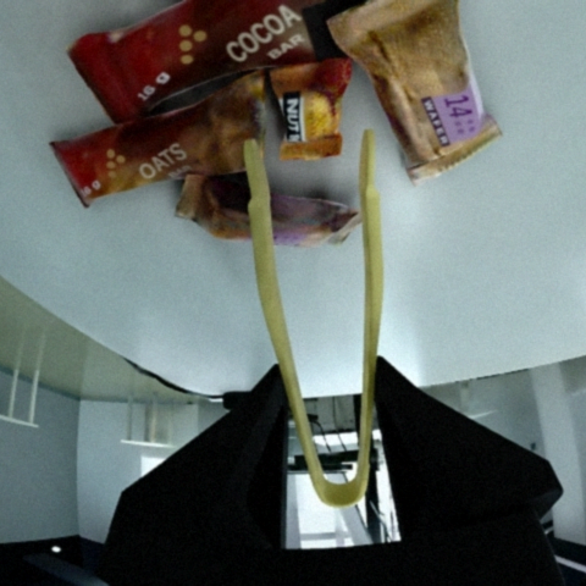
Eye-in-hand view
### How far does the hand need to go straight ahead to be even with the gold wrapped candy?
21 mm

### How far left/right, up/down and in/out from the fingertips is the point at (105,81)?
75 mm to the left, then 107 mm up, then 19 mm forward

### what correction lines the end effector up with the point at (236,402)? horizontal and vertical
142 mm to the left, then 314 mm down

### Does pointing the jaws straight at the gold wrapped candy require an upward or a downward shift in the gripper camera image?
up

### How far forward, along the gripper's axis, is the point at (236,402) from the tips of the jaws?
278 mm

### How much reach is still needed along the approach axis to get level with the point at (241,127)?
33 mm

### Find the left/right offset of the gold wrapped candy relative to the tips of the gripper.
7 mm to the left

